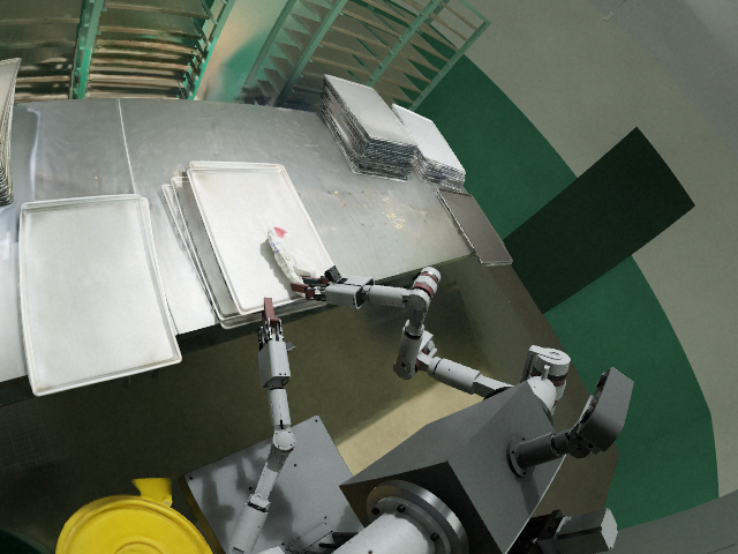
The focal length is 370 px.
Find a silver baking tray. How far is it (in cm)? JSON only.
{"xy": [100, 317], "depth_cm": 63.5}
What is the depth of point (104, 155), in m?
0.848
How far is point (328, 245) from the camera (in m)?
1.183
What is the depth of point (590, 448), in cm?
37.1
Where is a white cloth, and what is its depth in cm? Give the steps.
Pixel: (299, 261)
Edge pixels: (267, 229), (304, 275)
Size in pixels = sqrt((304 - 267)^2 + (275 - 229)^2) = 59 px
Real size ≈ 15.4 cm
Distance = focal length * real size / size in pixels = 370 * 15.4 / 59 = 96.6 cm
